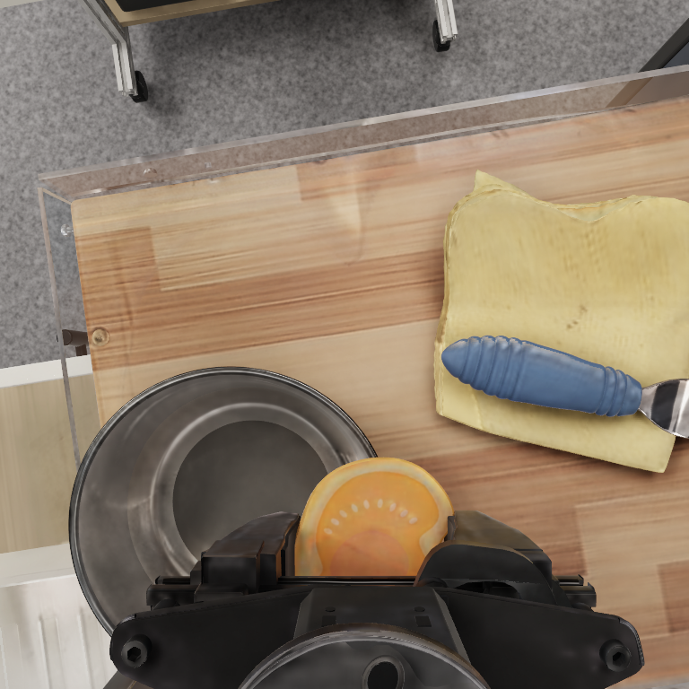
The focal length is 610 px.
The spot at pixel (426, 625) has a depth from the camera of 4.0 inches.
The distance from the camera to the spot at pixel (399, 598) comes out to 4.5 inches.
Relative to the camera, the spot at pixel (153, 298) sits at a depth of 10.9 inches.
